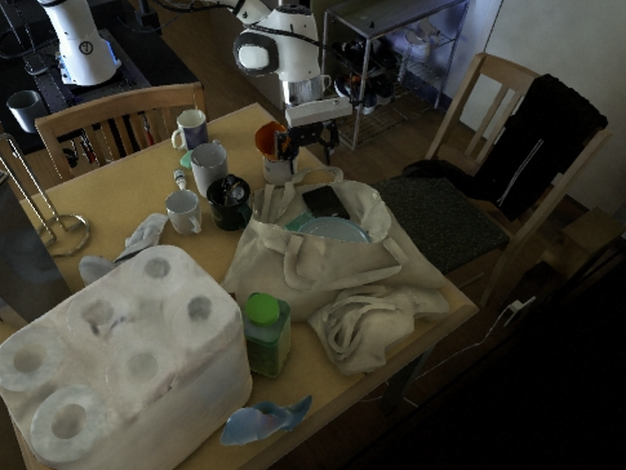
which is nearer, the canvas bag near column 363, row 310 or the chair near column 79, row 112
canvas bag
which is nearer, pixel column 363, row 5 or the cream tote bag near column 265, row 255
cream tote bag near column 265, row 255
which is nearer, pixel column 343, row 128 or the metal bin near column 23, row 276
metal bin near column 23, row 276
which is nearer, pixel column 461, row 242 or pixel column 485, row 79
pixel column 461, row 242
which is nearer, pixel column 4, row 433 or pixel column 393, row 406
pixel column 4, row 433
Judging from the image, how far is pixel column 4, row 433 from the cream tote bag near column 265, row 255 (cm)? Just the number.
62
